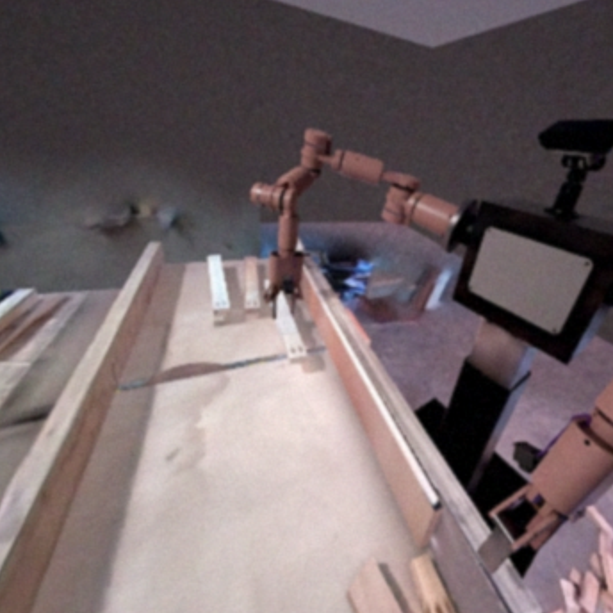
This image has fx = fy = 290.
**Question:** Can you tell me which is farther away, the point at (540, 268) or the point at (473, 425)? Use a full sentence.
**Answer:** Comparing the point at (473, 425) and the point at (540, 268), the more distant object is the point at (473, 425).

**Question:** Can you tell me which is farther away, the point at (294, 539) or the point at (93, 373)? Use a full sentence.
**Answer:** Comparing the point at (93, 373) and the point at (294, 539), the more distant object is the point at (93, 373).

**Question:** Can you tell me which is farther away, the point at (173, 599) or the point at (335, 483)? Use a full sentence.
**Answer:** Comparing the point at (335, 483) and the point at (173, 599), the more distant object is the point at (335, 483).

